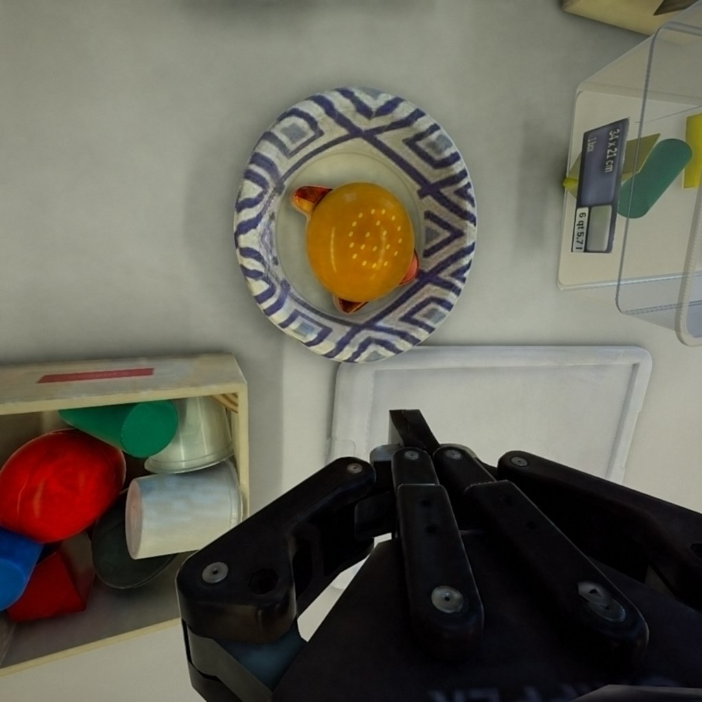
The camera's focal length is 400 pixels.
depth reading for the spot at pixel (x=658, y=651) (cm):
6.5
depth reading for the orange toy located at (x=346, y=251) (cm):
23.1
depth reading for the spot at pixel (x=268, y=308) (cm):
21.6
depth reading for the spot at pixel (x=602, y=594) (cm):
6.8
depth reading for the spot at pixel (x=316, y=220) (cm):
23.0
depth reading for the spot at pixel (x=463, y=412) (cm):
33.0
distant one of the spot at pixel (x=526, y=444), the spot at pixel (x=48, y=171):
spot at pixel (x=526, y=444)
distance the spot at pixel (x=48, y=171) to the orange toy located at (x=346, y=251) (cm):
15.3
